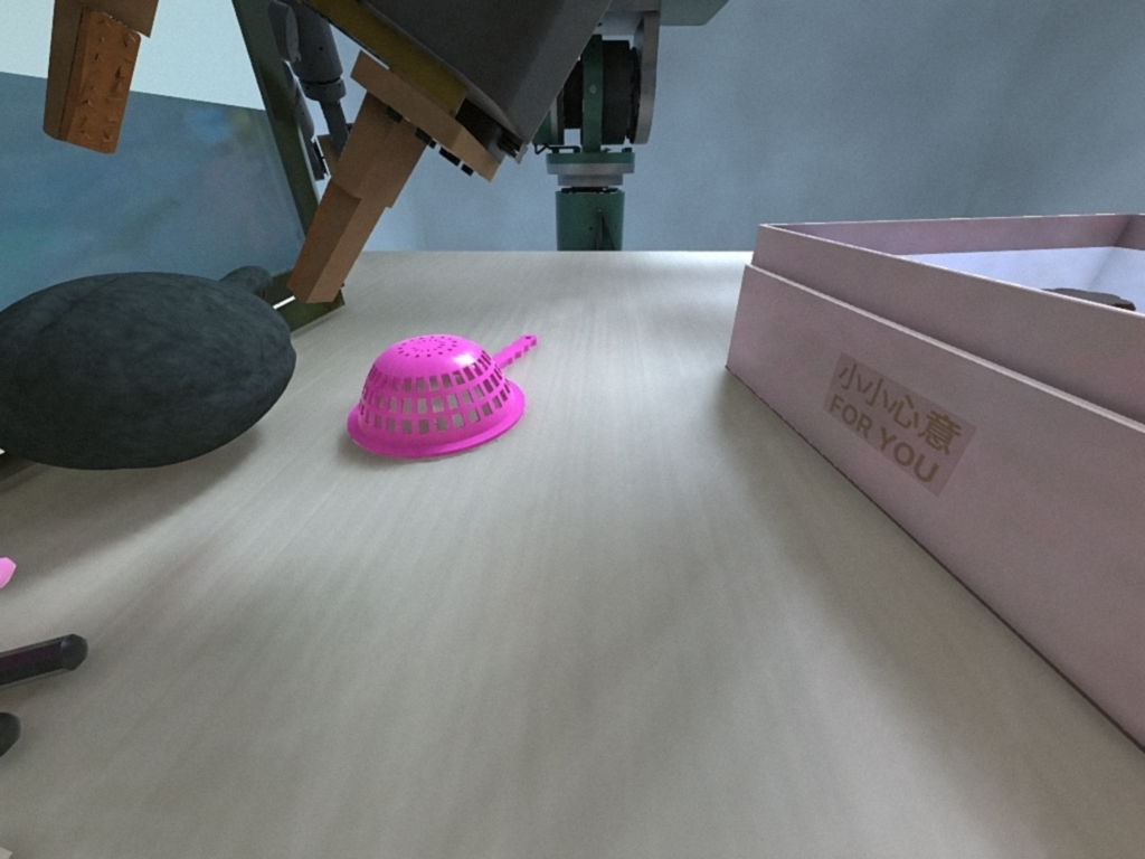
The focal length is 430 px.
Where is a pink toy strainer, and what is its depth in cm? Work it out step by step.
Position in the image: (401, 369)
Edge pixels: (361, 396), (524, 396)
Size in pixels = 524 - 361 = 163 px
Real size ≈ 6.8 cm
Depth = focal length * real size / size in pixels = 430 * 6.8 / 163 = 17.9 cm
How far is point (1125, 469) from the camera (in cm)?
7.9
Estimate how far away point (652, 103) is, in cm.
52.7
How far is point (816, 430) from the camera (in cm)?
16.1
